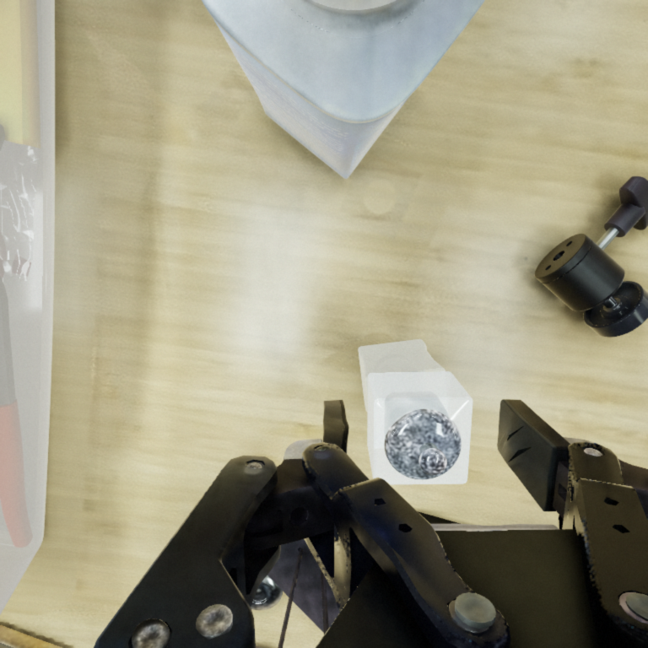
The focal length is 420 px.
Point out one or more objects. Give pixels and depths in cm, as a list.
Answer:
- small clear container (395, 395): 15.9 cm

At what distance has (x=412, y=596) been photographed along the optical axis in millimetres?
67

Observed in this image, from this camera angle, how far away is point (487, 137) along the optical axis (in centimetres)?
20.5

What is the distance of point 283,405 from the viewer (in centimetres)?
24.1

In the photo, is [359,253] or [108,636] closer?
[108,636]

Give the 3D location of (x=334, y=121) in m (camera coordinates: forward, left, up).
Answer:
(0.104, -0.003, 0.050)

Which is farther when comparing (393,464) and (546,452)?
(393,464)

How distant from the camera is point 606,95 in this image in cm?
20.0

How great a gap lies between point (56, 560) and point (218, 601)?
276 mm

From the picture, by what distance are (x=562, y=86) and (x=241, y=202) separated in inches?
6.49

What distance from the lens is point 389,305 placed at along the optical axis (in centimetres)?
22.6

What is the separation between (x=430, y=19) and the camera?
86mm

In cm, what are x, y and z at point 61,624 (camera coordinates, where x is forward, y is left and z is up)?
(28.2, 17.8, -20.4)

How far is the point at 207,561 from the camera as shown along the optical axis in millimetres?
77

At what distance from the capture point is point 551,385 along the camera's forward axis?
23.6 cm

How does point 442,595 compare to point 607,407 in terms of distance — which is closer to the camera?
point 442,595

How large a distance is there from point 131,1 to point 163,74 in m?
0.033

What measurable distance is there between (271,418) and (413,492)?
0.323 feet
